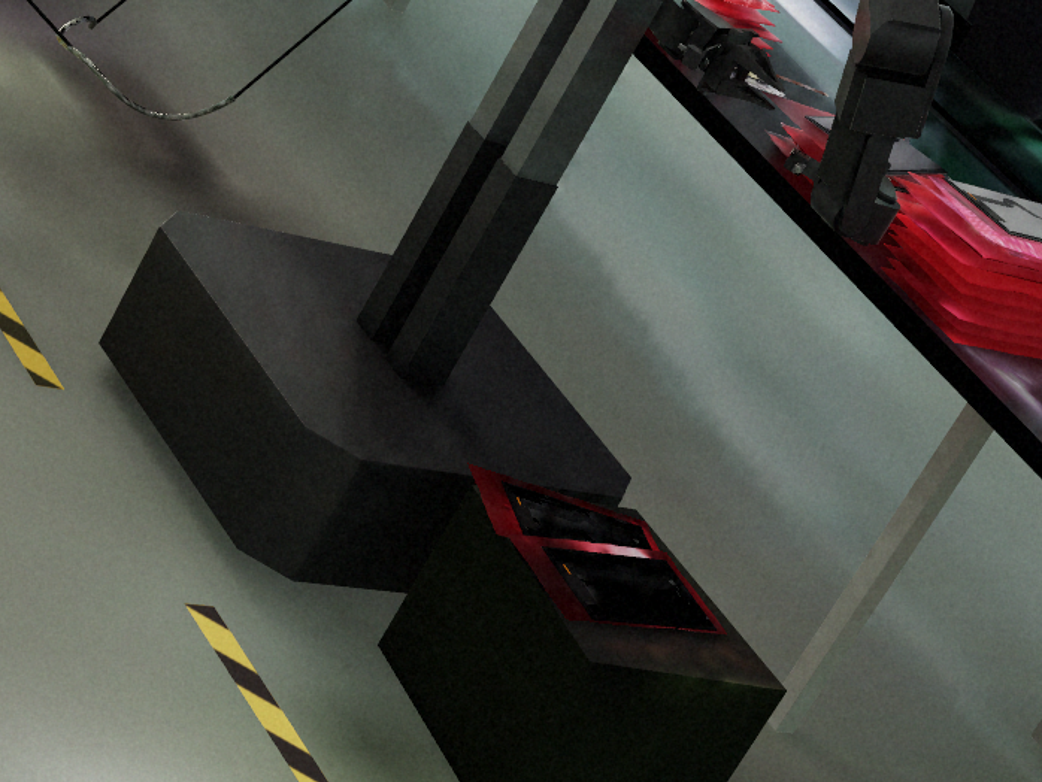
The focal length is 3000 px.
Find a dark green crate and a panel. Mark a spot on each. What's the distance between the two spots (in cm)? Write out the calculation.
Dark green crate: pixel (566, 724), depth: about 384.3 cm
Panel: pixel (605, 593), depth: about 395.1 cm
Offset in the image plane: about 17.0 cm
Depth offset = 395.1 - 384.3 = 10.8 cm
Total distance = sqrt(offset in the image plane^2 + depth offset^2) = sqrt(17.0^2 + 10.8^2) = 20.1 cm
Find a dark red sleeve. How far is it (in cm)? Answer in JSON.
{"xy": [539, 557], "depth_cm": 394.3}
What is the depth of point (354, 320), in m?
4.379
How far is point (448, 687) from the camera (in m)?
4.005
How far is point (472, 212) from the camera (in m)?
4.219
